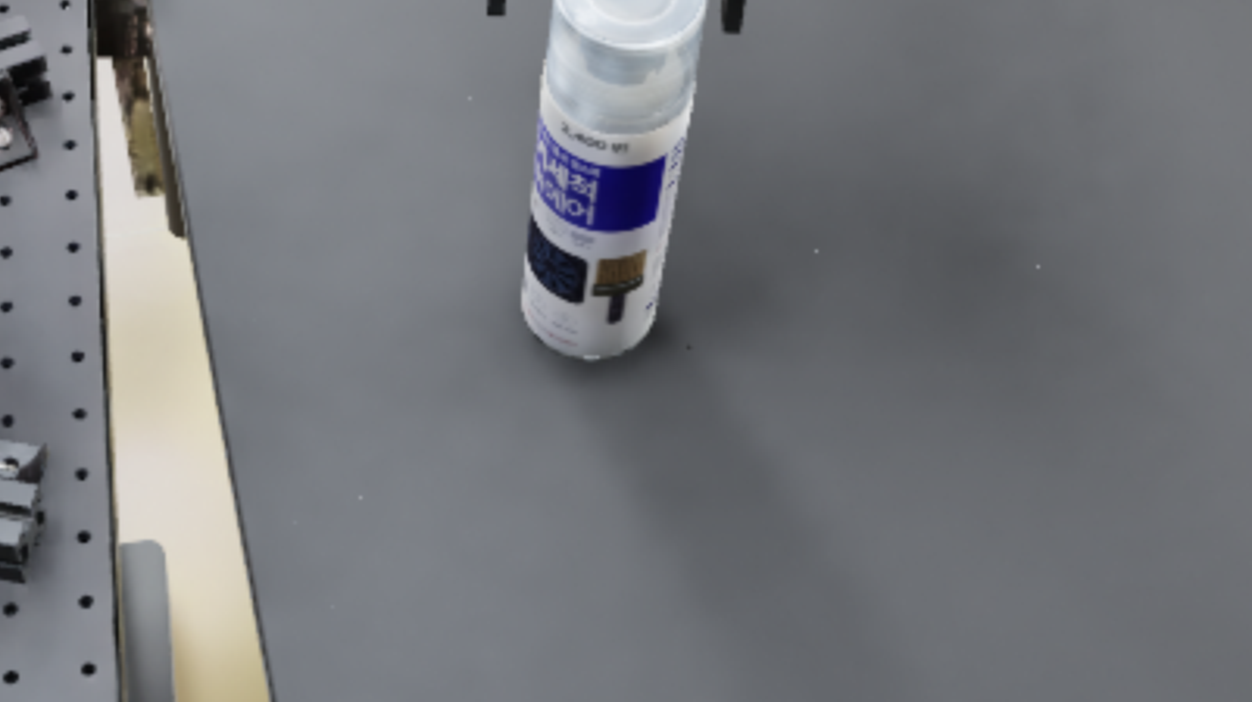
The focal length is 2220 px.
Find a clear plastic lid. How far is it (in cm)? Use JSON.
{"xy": [604, 17], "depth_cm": 83.1}
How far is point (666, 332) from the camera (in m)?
1.004
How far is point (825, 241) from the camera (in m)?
1.038
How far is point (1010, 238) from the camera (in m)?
1.043
